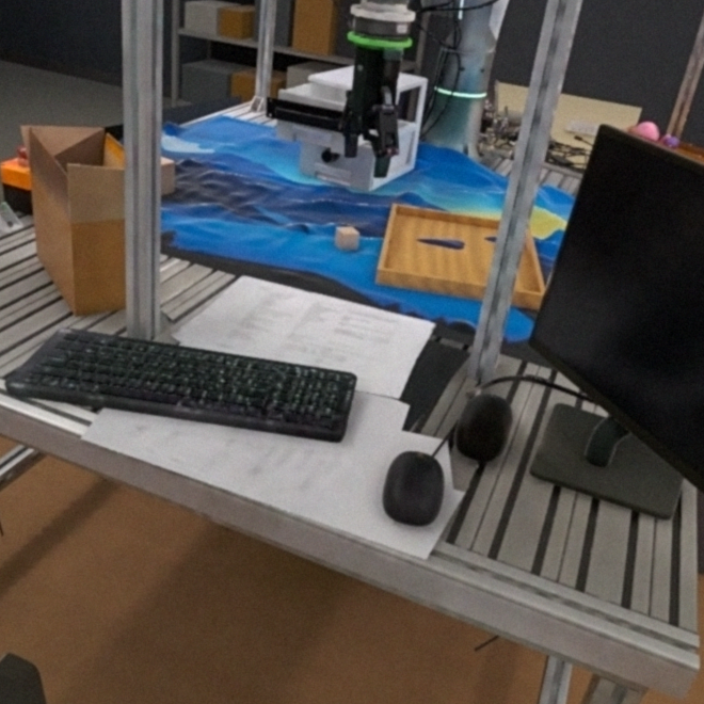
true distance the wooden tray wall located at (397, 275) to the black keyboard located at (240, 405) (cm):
43.3
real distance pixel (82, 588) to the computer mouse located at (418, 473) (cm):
107.2
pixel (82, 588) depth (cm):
155.0
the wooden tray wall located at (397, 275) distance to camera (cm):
118.0
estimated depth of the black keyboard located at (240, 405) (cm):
83.4
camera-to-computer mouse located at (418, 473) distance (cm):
74.5
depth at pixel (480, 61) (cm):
168.4
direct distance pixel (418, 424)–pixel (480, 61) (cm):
108.8
